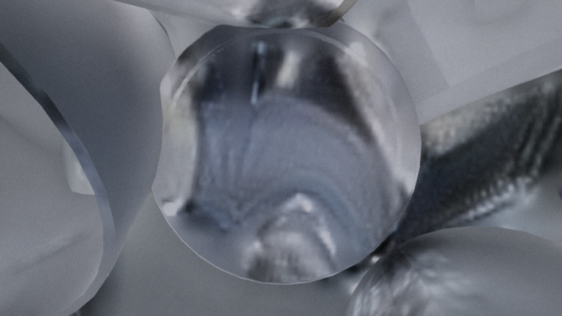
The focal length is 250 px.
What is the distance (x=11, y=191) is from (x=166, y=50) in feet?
0.256

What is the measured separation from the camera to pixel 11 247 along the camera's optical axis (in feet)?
0.264

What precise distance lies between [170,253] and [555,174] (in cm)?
12.6

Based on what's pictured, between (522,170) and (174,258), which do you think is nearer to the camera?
(522,170)

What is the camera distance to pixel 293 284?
0.283 ft

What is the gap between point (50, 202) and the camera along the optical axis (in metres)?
0.096

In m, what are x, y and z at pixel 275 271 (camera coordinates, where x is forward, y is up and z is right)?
(0.073, -0.033, -0.002)

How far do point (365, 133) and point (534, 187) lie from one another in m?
0.051

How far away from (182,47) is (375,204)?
0.087m

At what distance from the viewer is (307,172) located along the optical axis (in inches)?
2.87

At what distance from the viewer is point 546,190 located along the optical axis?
2.85 inches

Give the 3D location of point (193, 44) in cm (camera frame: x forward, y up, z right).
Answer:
(7.2, 3.2, -2.5)

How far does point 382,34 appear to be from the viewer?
0.240 feet

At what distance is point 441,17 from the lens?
6.1 centimetres

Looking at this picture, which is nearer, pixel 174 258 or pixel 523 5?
pixel 523 5

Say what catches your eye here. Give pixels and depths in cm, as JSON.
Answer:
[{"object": "clear cylinder", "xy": [318, 130], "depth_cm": 7.2}]

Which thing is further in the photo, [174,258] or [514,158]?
[174,258]

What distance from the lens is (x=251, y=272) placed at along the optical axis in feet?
0.242
